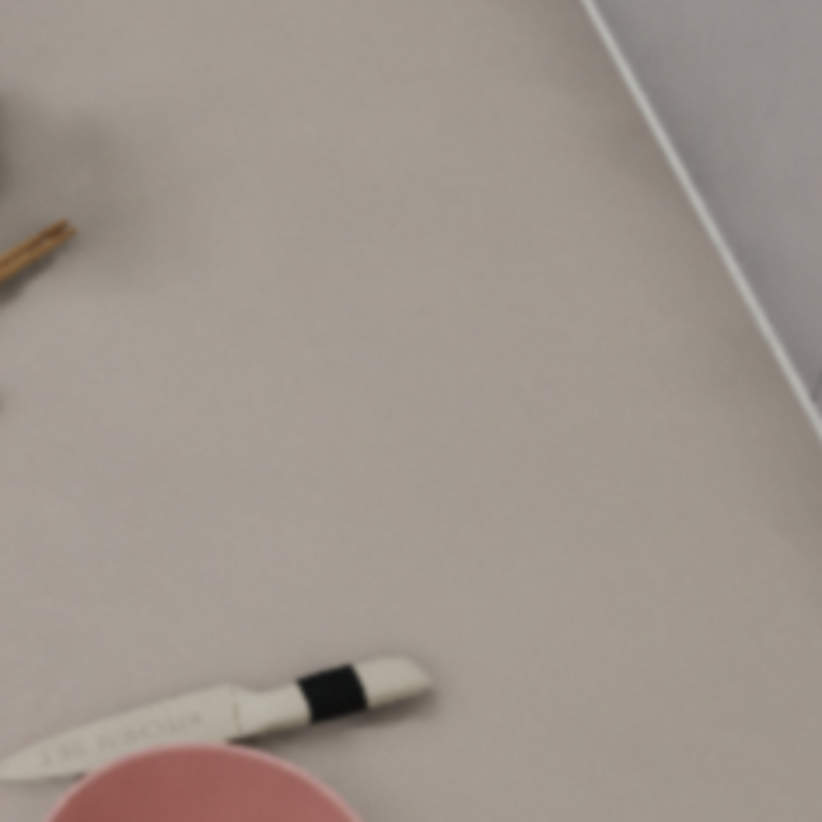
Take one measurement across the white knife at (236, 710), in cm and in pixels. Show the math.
Real span ≈ 19.5 cm
Endpoints: (3, 760), (426, 671)
Span in the image = √((426 − 3)² + (760 − 671)²) = 432 px
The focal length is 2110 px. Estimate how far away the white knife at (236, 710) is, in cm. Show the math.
Depth = focal length × real span / span in the image = 2110 × 19.5 / 432 = 95.2 cm
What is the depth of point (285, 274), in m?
1.158
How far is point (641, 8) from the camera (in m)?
1.295
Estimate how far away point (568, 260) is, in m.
1.187
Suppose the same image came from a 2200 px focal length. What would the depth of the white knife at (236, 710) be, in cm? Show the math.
Depth = focal length × real span / span in the image = 2200 × 19.5 / 432 = 99.3 cm
